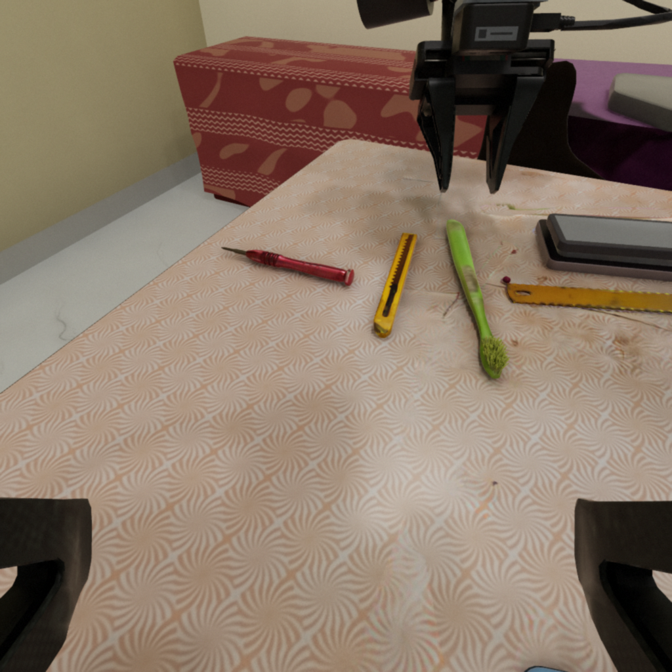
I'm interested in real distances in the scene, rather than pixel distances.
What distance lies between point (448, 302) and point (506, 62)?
0.601 ft

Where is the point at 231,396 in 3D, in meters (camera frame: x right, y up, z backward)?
(-0.064, -0.037, -0.259)

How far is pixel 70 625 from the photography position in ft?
0.571

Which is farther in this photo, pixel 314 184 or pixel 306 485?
pixel 314 184

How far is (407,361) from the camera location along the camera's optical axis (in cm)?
27.9

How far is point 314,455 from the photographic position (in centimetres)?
23.0

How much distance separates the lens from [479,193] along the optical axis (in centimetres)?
45.7

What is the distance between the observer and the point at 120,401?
0.257 metres

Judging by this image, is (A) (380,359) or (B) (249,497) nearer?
(B) (249,497)

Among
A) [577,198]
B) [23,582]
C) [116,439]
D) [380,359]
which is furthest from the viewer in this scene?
[577,198]

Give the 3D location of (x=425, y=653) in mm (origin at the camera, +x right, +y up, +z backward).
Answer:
(35, -124, -166)

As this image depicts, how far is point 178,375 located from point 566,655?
239 mm

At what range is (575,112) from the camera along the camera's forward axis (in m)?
0.590

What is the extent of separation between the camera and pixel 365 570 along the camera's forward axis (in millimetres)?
188

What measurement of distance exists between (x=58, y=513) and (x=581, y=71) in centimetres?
98.2

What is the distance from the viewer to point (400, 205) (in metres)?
0.438

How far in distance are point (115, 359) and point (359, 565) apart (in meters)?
0.201
